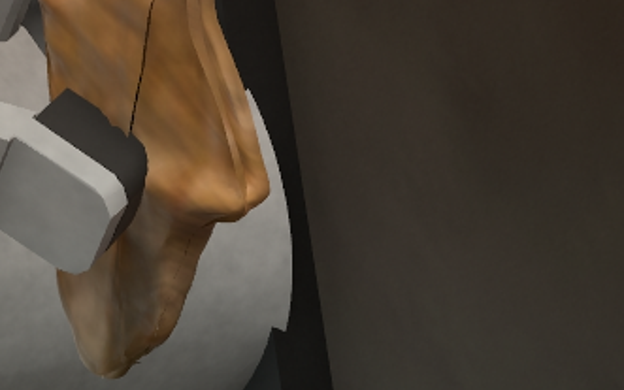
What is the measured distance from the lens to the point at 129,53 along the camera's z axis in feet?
1.590

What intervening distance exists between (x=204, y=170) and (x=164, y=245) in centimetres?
1.6

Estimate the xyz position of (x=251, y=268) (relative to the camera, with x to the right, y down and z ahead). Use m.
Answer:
(-0.019, 0.023, 1.071)

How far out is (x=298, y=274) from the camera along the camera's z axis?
109.0cm

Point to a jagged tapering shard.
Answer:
(181, 59)

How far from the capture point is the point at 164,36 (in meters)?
0.481

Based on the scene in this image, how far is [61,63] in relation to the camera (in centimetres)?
49.7

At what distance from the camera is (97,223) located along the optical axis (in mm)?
486

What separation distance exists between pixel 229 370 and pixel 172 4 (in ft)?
2.036

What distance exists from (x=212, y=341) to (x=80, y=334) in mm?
557

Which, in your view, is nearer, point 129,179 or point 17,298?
point 129,179

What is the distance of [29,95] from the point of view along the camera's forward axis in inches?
41.57

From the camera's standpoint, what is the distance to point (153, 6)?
480mm

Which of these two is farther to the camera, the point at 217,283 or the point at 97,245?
the point at 217,283

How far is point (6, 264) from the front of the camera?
103.1 cm

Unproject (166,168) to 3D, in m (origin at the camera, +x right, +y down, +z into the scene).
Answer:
(-0.021, -0.004, 0.491)
